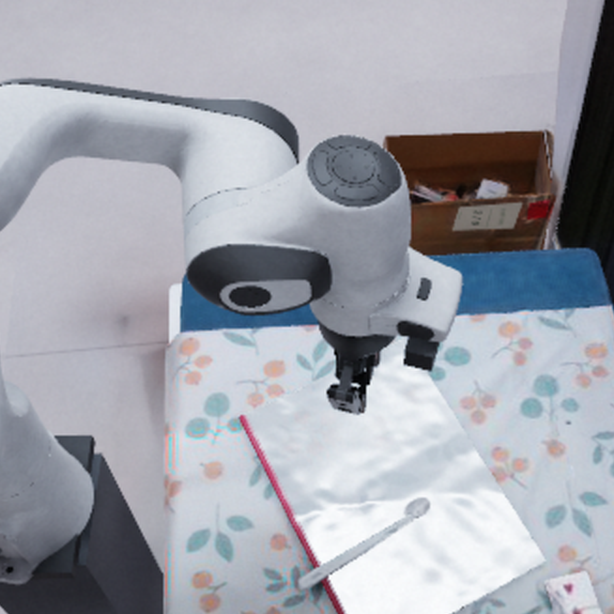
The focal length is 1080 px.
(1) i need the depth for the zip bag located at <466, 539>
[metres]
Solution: Approx. 1.27 m.
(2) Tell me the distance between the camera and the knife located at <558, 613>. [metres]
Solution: Approx. 1.21 m.
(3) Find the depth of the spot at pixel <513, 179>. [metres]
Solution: Approx. 2.36 m.
